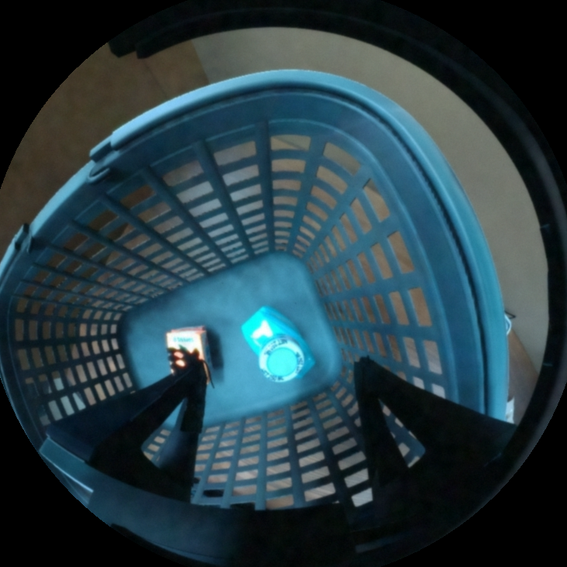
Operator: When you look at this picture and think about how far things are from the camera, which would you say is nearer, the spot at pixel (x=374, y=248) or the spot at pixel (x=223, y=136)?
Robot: That's the spot at pixel (x=223, y=136).
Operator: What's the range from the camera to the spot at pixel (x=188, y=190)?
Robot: Approximately 354 millimeters.
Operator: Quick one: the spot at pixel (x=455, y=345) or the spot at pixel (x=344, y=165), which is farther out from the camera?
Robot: That's the spot at pixel (x=344, y=165).
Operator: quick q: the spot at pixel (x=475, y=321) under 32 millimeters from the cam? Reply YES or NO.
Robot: NO.
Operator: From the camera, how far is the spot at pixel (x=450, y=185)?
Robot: The depth is 64 millimeters.
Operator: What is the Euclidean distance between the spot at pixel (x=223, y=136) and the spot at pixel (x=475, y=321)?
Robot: 163 millimeters or so.
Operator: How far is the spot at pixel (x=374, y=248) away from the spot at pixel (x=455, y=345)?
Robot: I'd say 297 millimeters.
